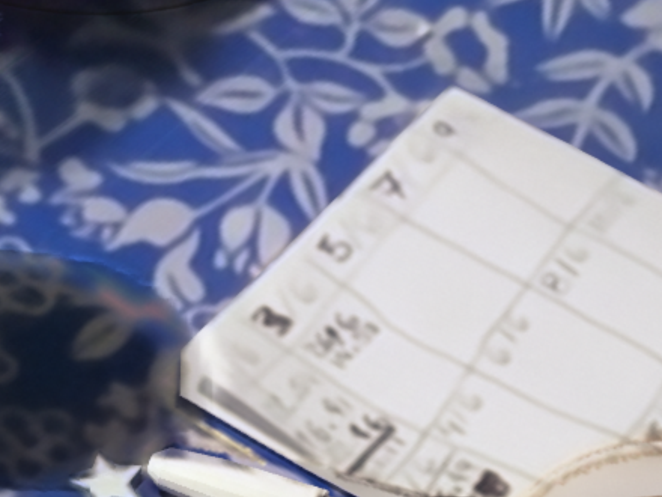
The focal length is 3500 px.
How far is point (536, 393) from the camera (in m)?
0.71
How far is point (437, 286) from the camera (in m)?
0.73
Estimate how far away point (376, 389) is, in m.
0.71
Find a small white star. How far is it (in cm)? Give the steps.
Location: (115, 484)
Endpoints: (69, 478), (132, 485)
Apparent size = √((132 − 69)² + (485 − 478)²) = 63 px
Actual size ≈ 1.3 cm
Depth = focal length × actual size ÷ apparent size = 3500 × 1.3 ÷ 63 = 72.2 cm
